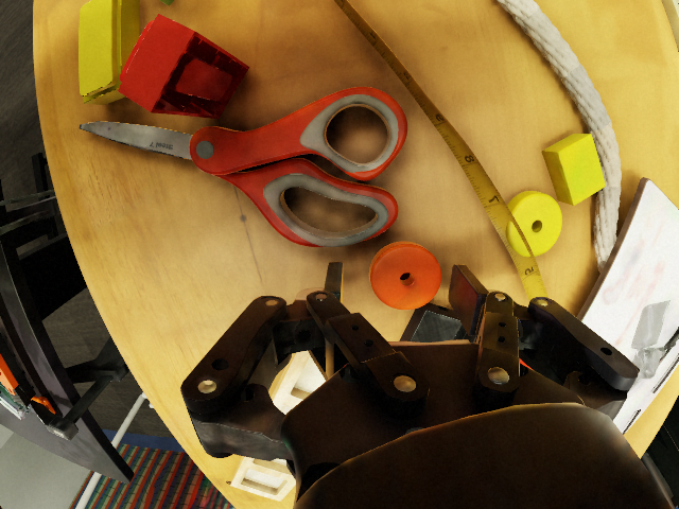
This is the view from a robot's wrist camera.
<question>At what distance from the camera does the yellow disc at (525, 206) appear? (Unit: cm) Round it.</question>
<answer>15cm</answer>
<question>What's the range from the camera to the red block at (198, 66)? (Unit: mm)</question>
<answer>100mm</answer>
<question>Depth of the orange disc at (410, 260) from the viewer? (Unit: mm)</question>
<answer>163mm</answer>
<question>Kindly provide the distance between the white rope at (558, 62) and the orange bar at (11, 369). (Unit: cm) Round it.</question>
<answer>56cm</answer>
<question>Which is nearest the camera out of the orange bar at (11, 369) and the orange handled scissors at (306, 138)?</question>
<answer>the orange handled scissors</answer>
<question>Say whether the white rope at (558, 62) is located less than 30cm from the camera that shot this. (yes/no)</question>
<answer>yes</answer>
